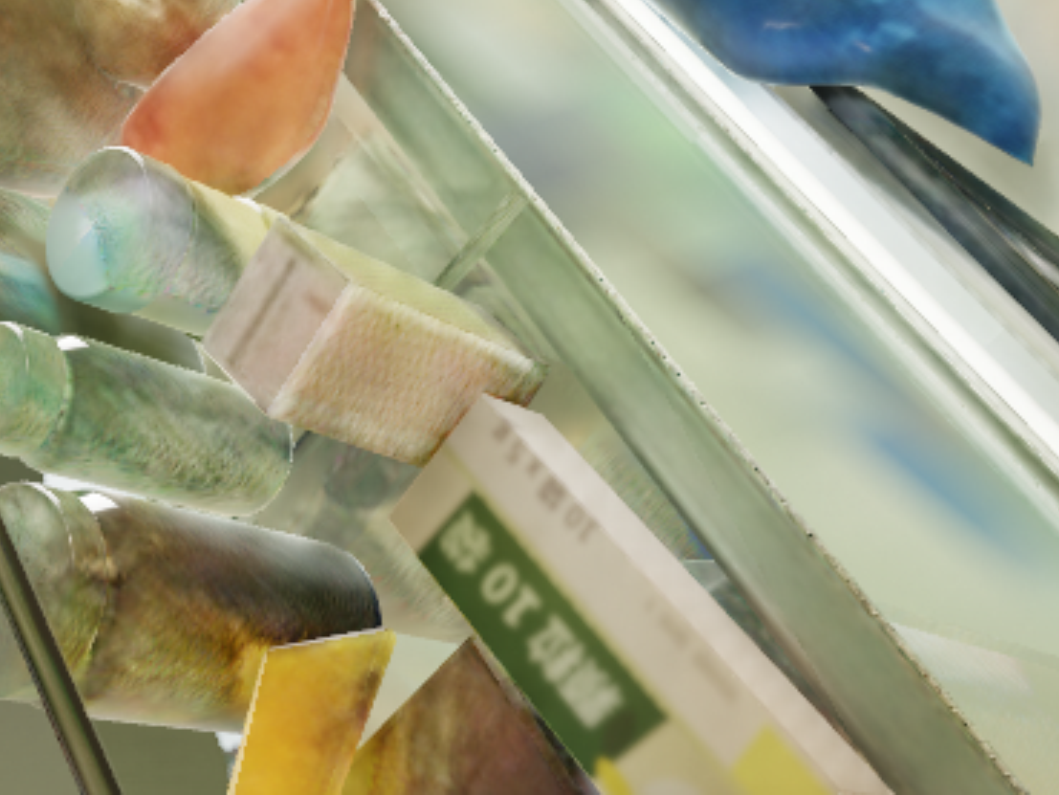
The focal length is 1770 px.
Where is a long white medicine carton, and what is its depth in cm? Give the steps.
Location: (561, 629)
Opposite edges: (546, 723), (698, 582)
Size in pixels = √((698 − 546)² + (723 − 582)²) = 207 px
Physical size ≈ 5.1 cm
Distance = focal length × physical size / size in pixels = 1770 × 5.1 / 207 = 43.6 cm
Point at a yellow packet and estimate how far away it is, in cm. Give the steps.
Location: (308, 733)
Opposite edges: (252, 695), (364, 725)
Size in pixels = √((364 − 252)² + (725 − 695)²) = 116 px
Physical size ≈ 3.0 cm
Distance = focal length × physical size / size in pixels = 1770 × 3.0 / 116 = 45.8 cm
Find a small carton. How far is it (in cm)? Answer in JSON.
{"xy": [371, 342], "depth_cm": 44.4}
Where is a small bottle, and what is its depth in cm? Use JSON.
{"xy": [130, 400], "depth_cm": 49.5}
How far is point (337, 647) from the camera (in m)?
0.470
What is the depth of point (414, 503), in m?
0.472
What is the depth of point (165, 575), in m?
0.443
